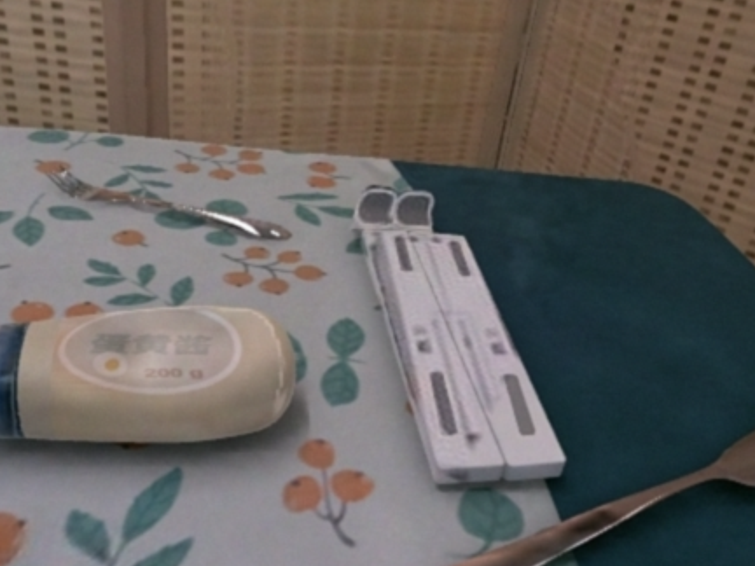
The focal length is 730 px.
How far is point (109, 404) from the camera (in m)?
0.307
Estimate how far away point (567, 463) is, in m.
0.358
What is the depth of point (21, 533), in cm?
28.7
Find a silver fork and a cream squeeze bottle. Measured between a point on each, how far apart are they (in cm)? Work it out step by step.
Silver fork: at (268, 229), depth: about 51.5 cm
Cream squeeze bottle: at (65, 385), depth: about 30.5 cm
Difference in the image plane: about 9.2 cm
Depth difference = 51.5 - 30.5 = 21.0 cm
Total distance = sqrt(difference in the image plane^2 + depth difference^2) = sqrt(9.2^2 + 21.0^2) = 22.9 cm
